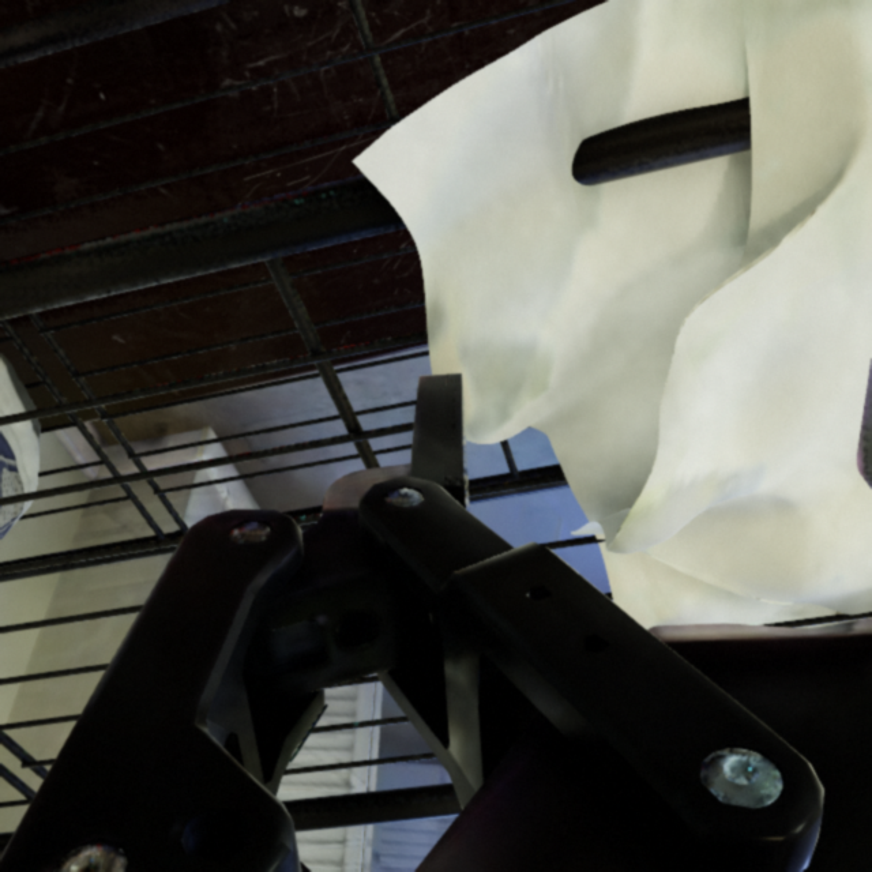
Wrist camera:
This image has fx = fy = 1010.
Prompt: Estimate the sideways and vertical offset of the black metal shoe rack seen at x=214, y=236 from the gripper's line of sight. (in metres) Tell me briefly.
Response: Adjust 0.088m to the left and 0.010m up.

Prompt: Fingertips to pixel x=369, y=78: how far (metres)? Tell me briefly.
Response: About 0.412m.

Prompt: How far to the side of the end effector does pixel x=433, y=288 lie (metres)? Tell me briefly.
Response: That's 0.038m to the left.

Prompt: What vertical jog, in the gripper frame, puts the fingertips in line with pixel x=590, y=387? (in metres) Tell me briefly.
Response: Move 0.031m down.

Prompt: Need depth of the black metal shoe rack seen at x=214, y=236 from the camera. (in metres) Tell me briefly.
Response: Estimated at 0.226m.

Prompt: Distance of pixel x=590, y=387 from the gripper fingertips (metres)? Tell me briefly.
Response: The fingertips are 0.079m from pixel x=590, y=387.

